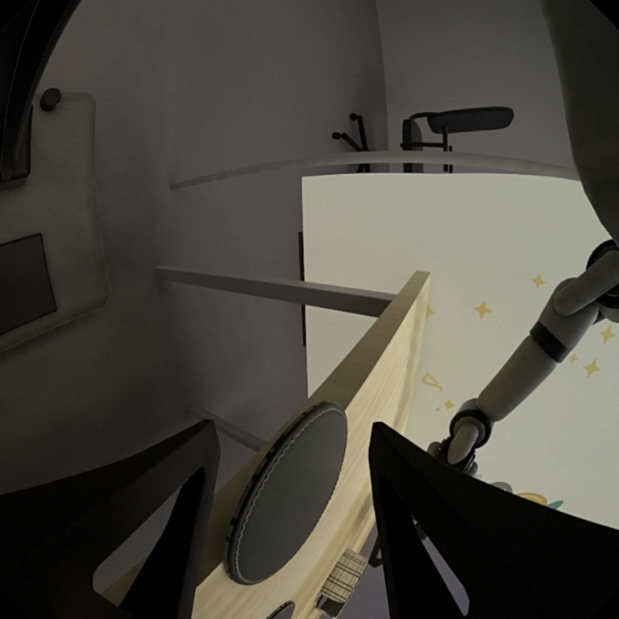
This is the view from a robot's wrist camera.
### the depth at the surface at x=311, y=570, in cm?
18.3 centimeters.

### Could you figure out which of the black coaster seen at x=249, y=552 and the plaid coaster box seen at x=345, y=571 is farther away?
The plaid coaster box.

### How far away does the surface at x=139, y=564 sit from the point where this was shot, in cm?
6.5 centimeters.

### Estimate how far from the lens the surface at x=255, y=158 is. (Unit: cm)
104.6 centimeters.

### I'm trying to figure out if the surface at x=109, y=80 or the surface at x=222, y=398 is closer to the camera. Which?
The surface at x=109, y=80.

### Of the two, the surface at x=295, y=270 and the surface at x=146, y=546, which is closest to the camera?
The surface at x=146, y=546.

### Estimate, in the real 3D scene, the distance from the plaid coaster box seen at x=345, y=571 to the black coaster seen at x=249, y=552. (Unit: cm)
32.5 centimeters.

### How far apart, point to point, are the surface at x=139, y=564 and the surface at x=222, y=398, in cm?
112.7 centimeters.

